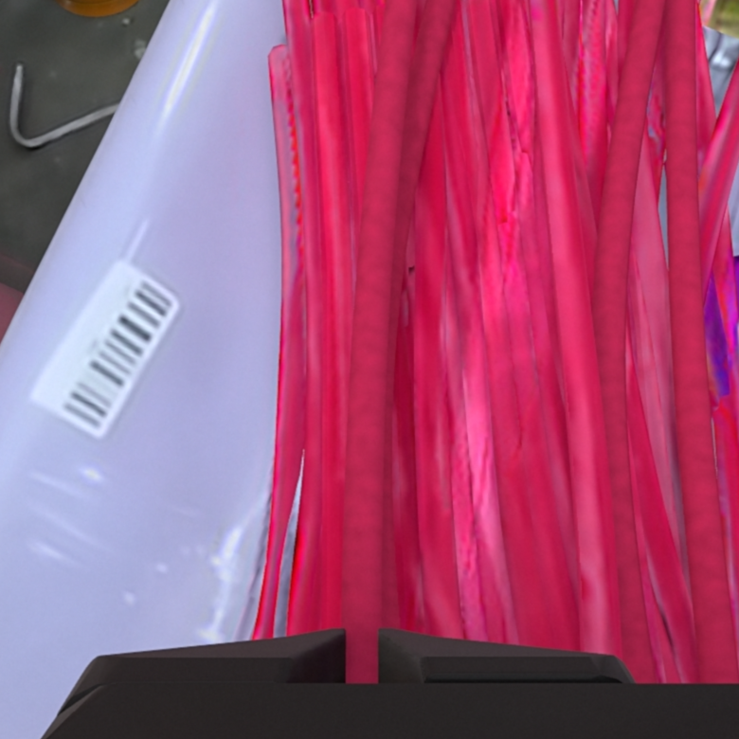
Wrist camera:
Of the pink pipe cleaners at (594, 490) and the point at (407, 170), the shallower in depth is the pink pipe cleaners at (594, 490).
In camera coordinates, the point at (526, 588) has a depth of 19.3 centimeters.
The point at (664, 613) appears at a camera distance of 19.8 centimeters.
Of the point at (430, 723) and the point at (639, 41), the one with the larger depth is the point at (639, 41).
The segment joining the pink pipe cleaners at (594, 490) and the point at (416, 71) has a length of 10.6 centimeters.
